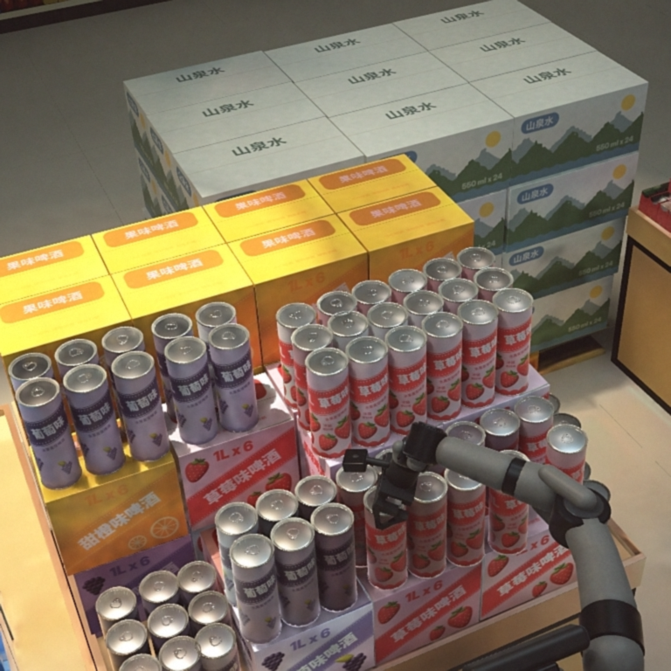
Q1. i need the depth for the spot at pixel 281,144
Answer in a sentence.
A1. It's roughly 3.08 metres from the lens.

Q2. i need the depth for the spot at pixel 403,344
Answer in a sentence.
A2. It's roughly 2.01 metres from the lens.

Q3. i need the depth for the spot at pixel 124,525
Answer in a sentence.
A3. It's roughly 2.15 metres from the lens.

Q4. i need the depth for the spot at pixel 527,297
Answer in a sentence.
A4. It's roughly 2.11 metres from the lens.

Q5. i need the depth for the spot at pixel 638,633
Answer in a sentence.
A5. It's roughly 1.48 metres from the lens.

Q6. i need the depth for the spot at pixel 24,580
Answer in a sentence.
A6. It's roughly 2.44 metres from the lens.

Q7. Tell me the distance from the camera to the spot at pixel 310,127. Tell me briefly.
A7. Close to 3.15 metres.

